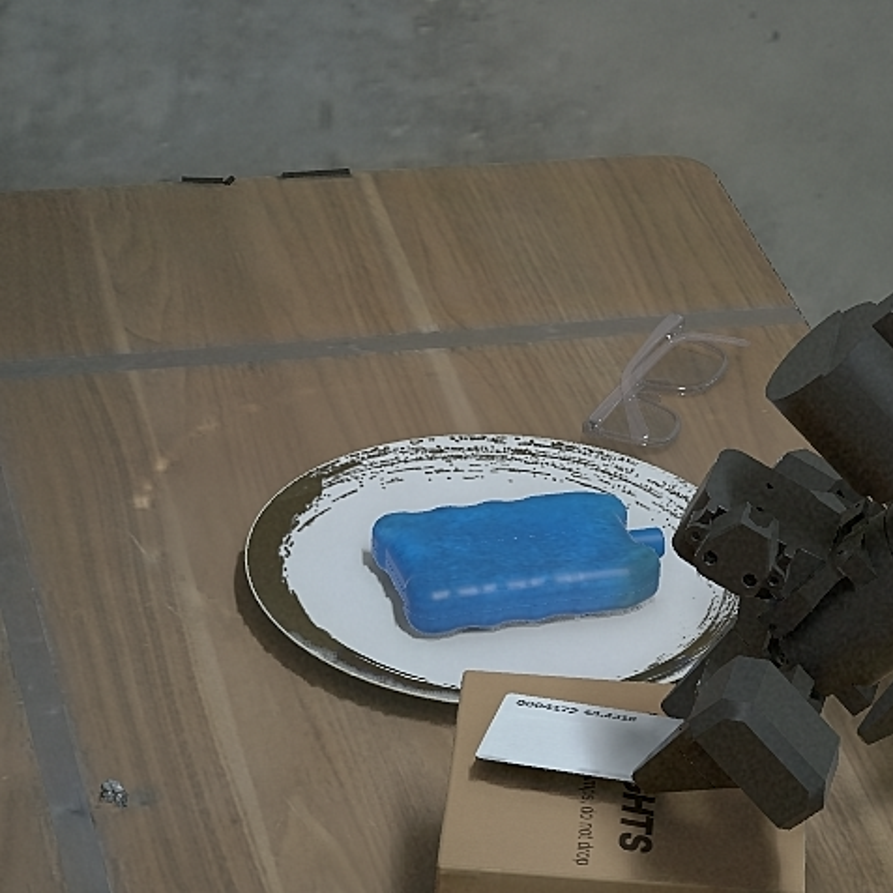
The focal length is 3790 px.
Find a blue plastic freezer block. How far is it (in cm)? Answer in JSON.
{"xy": [440, 545], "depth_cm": 188.9}
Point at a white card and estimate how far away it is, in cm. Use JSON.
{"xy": [586, 753], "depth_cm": 160.7}
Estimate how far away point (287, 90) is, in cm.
230.4
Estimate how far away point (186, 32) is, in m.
2.270
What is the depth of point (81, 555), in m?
1.920
